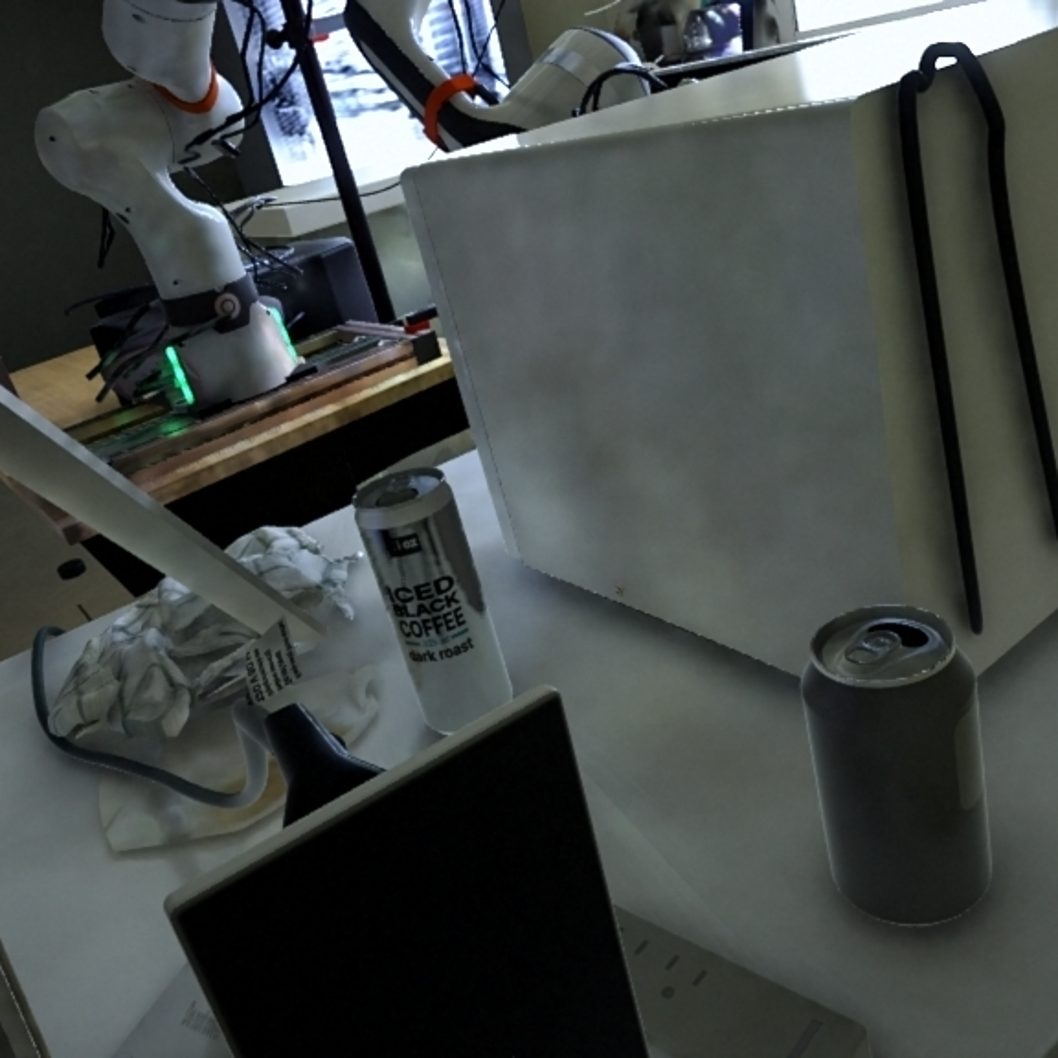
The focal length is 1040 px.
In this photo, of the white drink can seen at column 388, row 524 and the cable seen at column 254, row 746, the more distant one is the white drink can.
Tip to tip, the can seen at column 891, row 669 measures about 13 cm.
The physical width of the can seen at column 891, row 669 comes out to 6 cm.
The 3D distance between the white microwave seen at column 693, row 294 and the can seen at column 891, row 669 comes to 22 cm.
